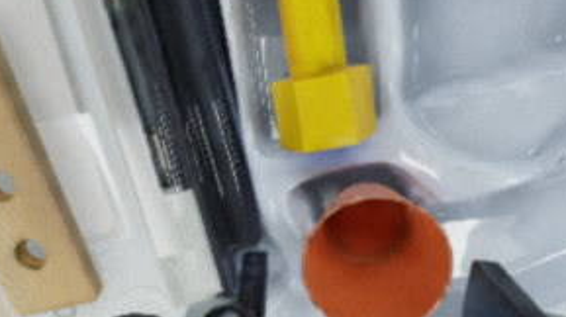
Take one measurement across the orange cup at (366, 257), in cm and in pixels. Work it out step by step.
True size ~ 4.2 cm
Opposite edges: (315, 223), (438, 305)
Size in pixels = sqrt((438 - 315)**2 + (305 - 223)**2) = 148 px
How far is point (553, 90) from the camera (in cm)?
16.5
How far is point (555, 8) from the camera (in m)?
0.168
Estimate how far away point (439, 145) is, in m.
0.170
